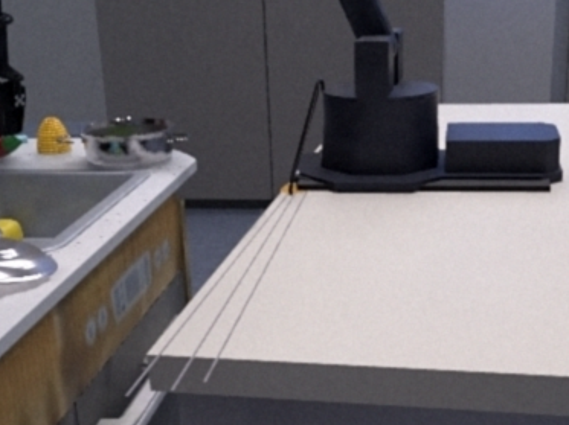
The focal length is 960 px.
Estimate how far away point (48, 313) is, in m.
0.659
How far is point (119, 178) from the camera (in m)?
0.950
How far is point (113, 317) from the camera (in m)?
0.788
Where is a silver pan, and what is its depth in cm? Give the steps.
Pixel: (136, 146)
Opposite edges: (58, 142), (171, 142)
Span in the image = 171 - 58 = 113 px
Actual span ≈ 12.2 cm
Distance = focal length · actual span / span in the image = 960 · 12.2 / 113 = 103.6 cm
